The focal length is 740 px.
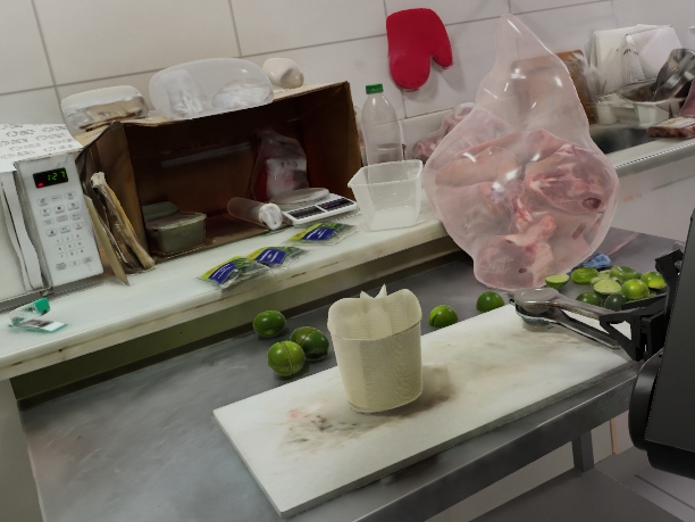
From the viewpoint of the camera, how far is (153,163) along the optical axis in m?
1.793

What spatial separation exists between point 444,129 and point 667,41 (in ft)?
2.832

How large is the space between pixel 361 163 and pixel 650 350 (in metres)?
0.938

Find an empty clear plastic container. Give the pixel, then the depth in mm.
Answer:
(396,200), 1461 mm

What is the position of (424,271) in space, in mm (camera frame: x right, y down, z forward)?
(158, 20, 1507)

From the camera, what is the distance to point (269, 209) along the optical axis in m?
1.615

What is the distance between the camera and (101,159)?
5.650 feet

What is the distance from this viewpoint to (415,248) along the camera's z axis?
154.4 centimetres

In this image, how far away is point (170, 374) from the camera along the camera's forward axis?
1.227 meters

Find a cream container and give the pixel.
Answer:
(369, 325)

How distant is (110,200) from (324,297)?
0.443 meters

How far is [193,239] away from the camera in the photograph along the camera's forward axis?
1.563 metres

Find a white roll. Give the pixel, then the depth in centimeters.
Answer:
(260, 212), 161.1 centimeters

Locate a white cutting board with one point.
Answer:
[342, 455]

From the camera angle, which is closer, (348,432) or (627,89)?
(348,432)

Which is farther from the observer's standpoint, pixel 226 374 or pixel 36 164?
pixel 36 164

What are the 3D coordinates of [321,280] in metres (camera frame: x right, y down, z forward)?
(-0.049, 0.037, 1.458)

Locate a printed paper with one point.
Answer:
[13, 146]

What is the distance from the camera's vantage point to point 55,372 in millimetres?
1265

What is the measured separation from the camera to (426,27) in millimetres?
2045

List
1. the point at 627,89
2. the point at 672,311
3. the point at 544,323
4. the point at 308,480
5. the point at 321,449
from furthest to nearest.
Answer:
1. the point at 627,89
2. the point at 544,323
3. the point at 321,449
4. the point at 308,480
5. the point at 672,311

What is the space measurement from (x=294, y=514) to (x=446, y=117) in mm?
1459
